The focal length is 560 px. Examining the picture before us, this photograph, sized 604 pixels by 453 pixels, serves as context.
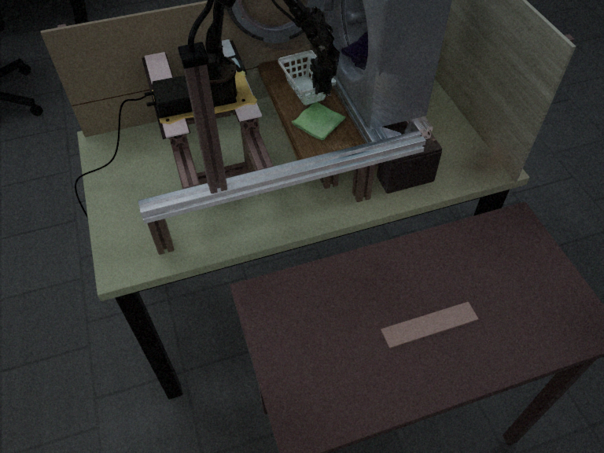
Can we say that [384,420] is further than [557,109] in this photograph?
No

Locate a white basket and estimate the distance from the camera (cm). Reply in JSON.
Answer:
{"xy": [303, 84], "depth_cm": 149.2}

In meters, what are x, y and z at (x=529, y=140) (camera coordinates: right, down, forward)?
(0.564, -0.213, 1.383)

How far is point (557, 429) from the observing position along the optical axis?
1.816m

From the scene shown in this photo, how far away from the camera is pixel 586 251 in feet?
7.376

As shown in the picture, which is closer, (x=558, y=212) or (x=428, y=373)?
(x=428, y=373)

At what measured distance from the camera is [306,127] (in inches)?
55.97

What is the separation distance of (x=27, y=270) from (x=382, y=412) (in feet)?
5.491

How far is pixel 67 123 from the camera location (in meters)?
2.743

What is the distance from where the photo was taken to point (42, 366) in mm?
1961

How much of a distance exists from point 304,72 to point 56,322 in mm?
1308

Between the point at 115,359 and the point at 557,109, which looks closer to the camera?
the point at 115,359

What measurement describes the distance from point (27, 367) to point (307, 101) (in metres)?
1.372

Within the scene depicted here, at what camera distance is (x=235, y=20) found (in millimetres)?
1455

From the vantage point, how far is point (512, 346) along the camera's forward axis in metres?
1.198

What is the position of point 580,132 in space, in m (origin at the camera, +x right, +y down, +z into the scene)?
(1.332, -0.450, 2.675)

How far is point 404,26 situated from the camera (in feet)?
3.823

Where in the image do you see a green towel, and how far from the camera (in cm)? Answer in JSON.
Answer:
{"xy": [325, 119], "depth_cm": 144.1}

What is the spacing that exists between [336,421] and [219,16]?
0.877 metres
